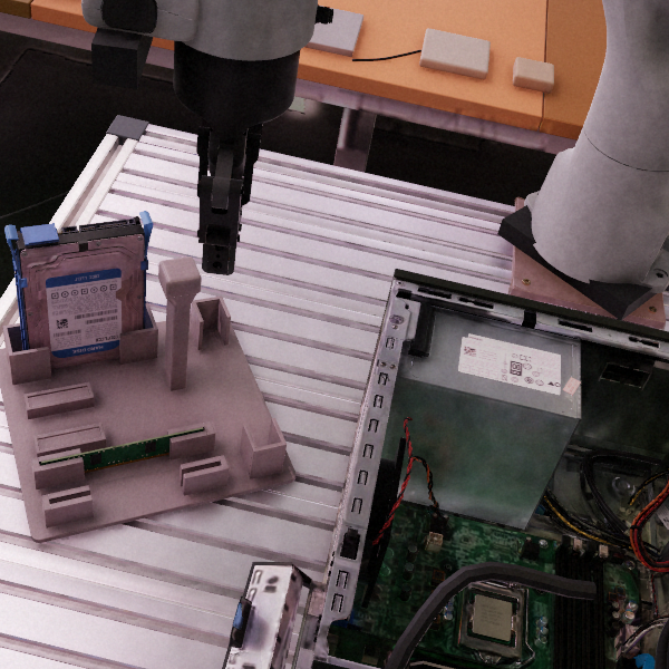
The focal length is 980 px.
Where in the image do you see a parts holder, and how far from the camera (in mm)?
[75,415], 850 mm

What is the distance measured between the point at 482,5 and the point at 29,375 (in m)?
1.093

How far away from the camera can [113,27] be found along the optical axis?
539 mm

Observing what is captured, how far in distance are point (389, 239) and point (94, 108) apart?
5.305 ft

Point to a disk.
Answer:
(88, 278)

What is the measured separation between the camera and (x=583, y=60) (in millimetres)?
1538

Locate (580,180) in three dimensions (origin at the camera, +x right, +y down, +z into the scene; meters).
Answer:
(0.251, -0.158, 0.998)

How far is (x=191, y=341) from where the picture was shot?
931 millimetres

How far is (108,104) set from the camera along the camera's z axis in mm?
2506

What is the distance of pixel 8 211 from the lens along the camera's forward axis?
2160mm

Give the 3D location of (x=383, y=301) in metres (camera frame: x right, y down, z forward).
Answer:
(0.051, -0.034, 1.020)

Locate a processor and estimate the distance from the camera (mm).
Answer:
(494,630), 739 mm

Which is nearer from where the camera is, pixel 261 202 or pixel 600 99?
pixel 600 99

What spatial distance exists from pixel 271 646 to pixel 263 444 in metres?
0.286

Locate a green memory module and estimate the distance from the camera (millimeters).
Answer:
(117, 455), 810 millimeters

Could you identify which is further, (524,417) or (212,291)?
(212,291)

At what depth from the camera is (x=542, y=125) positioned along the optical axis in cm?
141.0

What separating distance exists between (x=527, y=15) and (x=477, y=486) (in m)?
1.076

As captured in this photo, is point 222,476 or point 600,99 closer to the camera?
point 222,476

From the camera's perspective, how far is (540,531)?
0.828 metres

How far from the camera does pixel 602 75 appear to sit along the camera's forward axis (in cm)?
94.6
